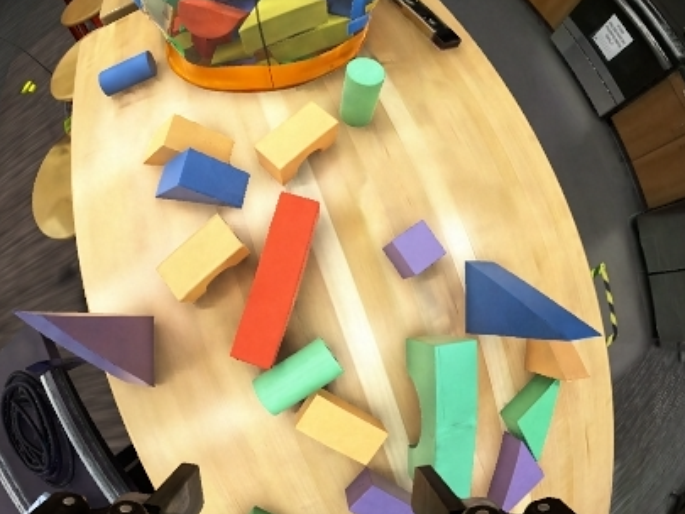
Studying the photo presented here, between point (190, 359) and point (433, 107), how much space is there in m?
0.389

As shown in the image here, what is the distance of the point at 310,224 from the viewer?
0.880 ft

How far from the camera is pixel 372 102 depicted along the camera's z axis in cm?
28.7

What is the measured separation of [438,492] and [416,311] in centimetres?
22.7

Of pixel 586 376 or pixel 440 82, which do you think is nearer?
pixel 586 376

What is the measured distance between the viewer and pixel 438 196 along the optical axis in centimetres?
32.5

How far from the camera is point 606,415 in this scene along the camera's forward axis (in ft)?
1.009

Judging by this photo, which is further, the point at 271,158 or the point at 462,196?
the point at 462,196

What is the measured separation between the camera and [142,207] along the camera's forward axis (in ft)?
0.957

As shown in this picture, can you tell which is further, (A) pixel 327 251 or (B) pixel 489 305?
(A) pixel 327 251

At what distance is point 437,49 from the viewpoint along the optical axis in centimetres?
36.6

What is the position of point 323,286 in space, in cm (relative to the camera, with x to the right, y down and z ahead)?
(-1.7, 2.8, 29.8)

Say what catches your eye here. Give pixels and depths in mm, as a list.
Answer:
- yellow arch block (188, 267): 250 mm
- tall blue triangle block (538, 313): 194 mm
- blue wedge block (195, 186): 261 mm
- green arch block (437, 384): 219 mm
- standing green cylinder block (367, 73): 259 mm
- tall purple triangle block (131, 344): 228 mm

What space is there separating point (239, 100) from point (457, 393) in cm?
36.7

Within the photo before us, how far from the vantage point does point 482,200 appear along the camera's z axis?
0.331 meters

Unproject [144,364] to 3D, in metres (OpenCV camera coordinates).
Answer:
(-0.187, 0.102, 0.248)

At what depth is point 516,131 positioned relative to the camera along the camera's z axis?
356 millimetres

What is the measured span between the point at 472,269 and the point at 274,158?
0.711 ft
